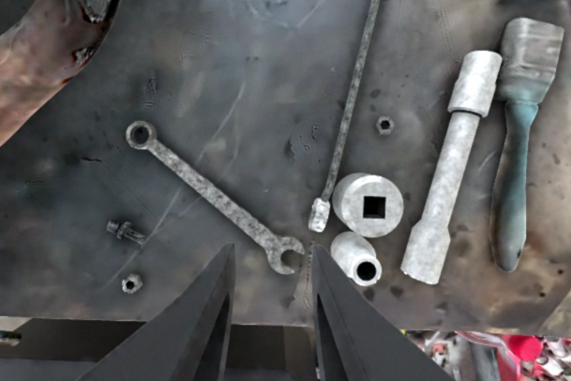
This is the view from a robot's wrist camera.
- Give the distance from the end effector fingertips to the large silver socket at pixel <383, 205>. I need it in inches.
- Around 4.1 inches
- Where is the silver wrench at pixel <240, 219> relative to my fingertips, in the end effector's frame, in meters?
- Left by 0.023 meters, down by 0.054 meters and forward by 0.087 meters
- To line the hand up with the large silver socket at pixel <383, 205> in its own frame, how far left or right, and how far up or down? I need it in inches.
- Right by 2.5 inches and down by 1.2 inches
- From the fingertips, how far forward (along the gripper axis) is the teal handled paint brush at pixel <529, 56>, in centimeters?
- Around 13.5 centimeters
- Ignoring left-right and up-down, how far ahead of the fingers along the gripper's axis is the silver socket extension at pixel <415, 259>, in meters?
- Around 0.068 meters
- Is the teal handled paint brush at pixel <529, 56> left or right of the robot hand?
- Right
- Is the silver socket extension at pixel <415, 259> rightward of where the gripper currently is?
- Yes
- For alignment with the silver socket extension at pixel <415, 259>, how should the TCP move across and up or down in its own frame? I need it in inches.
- Right by 3.5 inches and down by 2.7 inches
